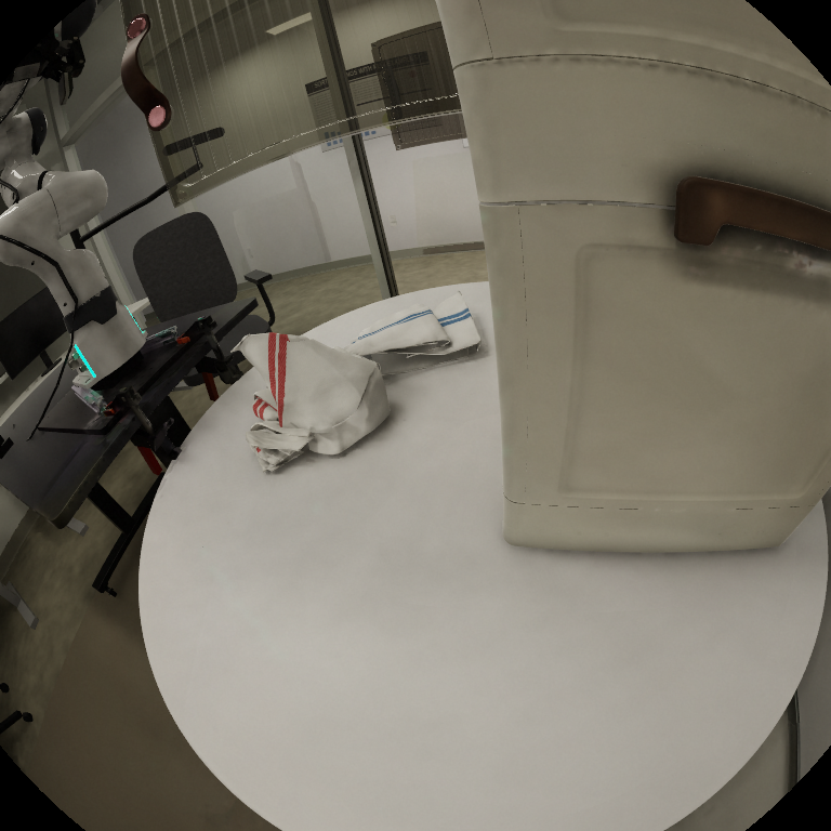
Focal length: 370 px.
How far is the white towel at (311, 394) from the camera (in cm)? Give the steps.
Actual size ≈ 14.2 cm
Endpoints: (299, 336), (324, 454)
Apparent size = √((324 - 299)² + (454 - 336)²) = 121 px
Distance = focal length · actual size / apparent size = 370 · 14.2 / 121 = 43.4 cm
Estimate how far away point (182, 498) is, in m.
0.419
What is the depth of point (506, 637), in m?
0.238
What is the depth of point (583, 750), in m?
0.156
